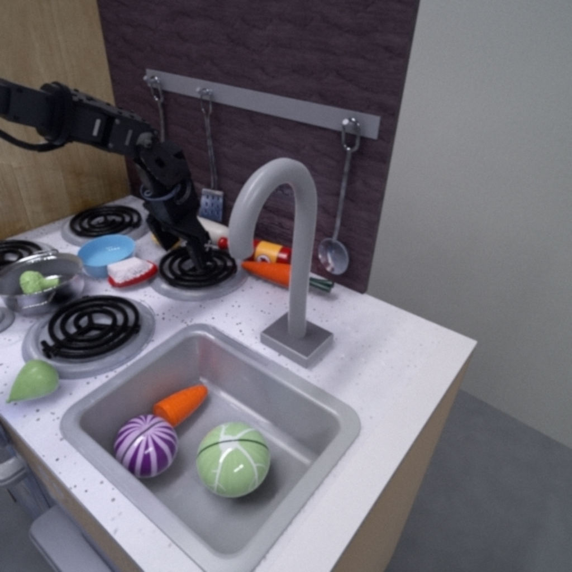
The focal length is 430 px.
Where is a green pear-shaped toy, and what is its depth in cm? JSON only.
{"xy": [44, 379], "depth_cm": 38.8}
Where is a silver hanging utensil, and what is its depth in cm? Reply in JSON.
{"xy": [328, 256], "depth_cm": 55.7}
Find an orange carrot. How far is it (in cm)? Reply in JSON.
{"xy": [260, 268], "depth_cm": 56.5}
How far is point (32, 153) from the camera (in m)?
0.623
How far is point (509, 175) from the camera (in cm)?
85.3
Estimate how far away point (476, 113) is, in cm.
84.5
